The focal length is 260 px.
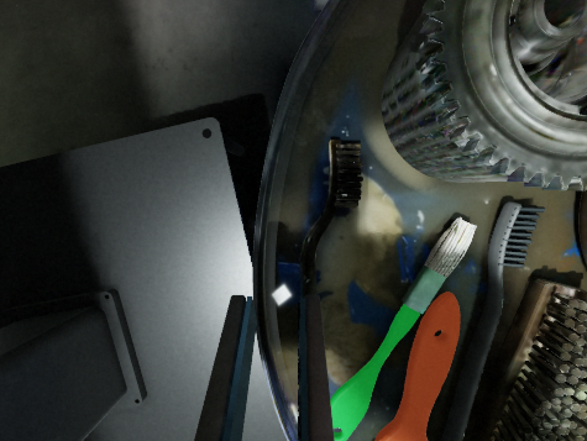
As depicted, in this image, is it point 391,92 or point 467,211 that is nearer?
point 391,92

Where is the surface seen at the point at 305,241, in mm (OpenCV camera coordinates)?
(7, 12, 152)

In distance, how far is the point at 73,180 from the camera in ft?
1.187

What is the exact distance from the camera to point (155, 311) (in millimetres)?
376

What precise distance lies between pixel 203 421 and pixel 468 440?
0.186m

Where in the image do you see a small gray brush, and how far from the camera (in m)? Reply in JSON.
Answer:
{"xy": [506, 255], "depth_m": 0.149}

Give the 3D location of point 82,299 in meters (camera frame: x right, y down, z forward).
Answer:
(-0.293, 0.110, 0.369)

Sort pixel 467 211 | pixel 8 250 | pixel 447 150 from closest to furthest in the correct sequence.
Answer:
pixel 447 150 → pixel 467 211 → pixel 8 250

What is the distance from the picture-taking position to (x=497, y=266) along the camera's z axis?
0.485 ft

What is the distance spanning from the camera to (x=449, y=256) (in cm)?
14.4

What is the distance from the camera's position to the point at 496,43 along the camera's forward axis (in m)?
0.078

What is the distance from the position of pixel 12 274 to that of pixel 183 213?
273mm

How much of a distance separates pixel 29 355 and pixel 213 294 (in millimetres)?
187

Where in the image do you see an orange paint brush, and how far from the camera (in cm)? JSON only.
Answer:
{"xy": [403, 432], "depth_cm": 16.0}

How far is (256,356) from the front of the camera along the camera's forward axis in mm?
373

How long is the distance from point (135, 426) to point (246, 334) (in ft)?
1.517

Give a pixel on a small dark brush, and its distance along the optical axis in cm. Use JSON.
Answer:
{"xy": [354, 162], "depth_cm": 14.5}

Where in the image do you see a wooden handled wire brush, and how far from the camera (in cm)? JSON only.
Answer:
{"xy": [536, 347], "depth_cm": 14.1}

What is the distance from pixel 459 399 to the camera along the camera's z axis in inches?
6.27

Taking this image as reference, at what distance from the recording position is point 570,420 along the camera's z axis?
0.428 ft

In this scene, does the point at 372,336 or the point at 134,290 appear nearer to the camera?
the point at 372,336
